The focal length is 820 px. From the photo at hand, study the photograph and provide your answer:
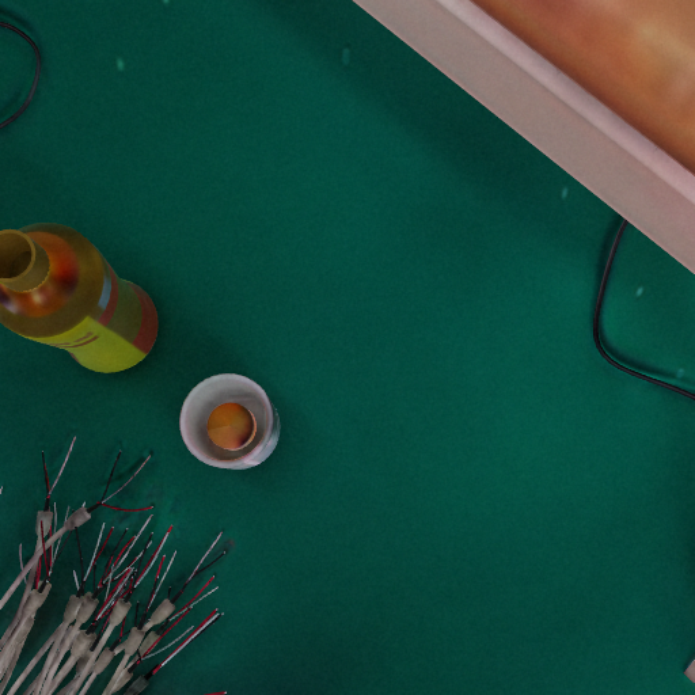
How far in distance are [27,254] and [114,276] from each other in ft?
0.204

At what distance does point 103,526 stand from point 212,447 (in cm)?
9.3

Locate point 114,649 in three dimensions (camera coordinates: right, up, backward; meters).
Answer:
(-0.164, -0.212, -0.574)

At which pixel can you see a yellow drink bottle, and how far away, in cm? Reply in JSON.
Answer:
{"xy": [64, 281], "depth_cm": 45.7}

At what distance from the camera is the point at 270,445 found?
1.889 ft

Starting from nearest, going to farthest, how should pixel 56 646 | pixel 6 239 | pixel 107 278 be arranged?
1. pixel 6 239
2. pixel 107 278
3. pixel 56 646

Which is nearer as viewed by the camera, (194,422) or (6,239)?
(6,239)

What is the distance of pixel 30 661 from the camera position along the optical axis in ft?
1.885

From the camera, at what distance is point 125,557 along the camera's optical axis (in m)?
0.571

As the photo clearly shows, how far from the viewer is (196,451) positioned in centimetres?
54.8

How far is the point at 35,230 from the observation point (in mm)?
471

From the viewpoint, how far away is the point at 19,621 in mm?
565

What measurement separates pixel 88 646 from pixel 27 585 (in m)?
0.061

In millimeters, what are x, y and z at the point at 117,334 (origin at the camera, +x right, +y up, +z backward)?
(-154, 9, -545)

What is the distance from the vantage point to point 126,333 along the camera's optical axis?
0.560 m

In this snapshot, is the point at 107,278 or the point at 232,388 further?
the point at 232,388

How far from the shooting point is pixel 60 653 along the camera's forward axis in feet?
1.843

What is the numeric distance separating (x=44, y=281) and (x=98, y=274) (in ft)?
0.116
